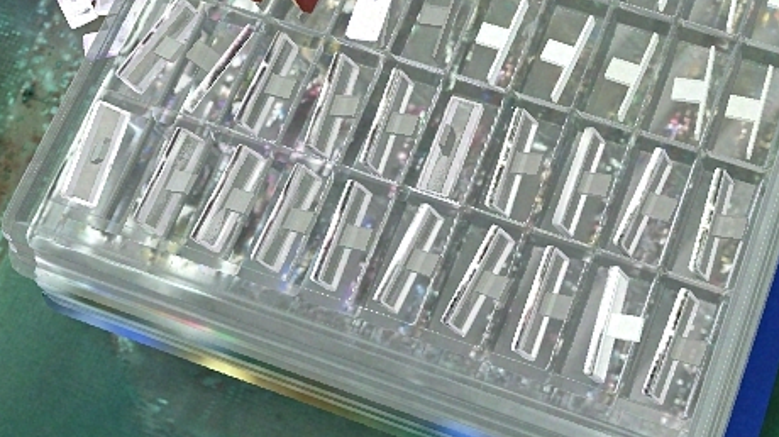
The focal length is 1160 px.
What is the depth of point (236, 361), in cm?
41.0
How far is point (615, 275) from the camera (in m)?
0.370
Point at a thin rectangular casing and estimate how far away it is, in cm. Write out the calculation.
Location: (149, 61)
Edges: (129, 86), (194, 7)
Apparent size = sqrt((194 - 129)^2 + (86 - 7)^2) = 102 px
Actual size: about 3.6 cm
Depth = focal length * actual size / apparent size = 1160 * 3.6 / 102 = 40.9 cm
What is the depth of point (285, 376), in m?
0.402
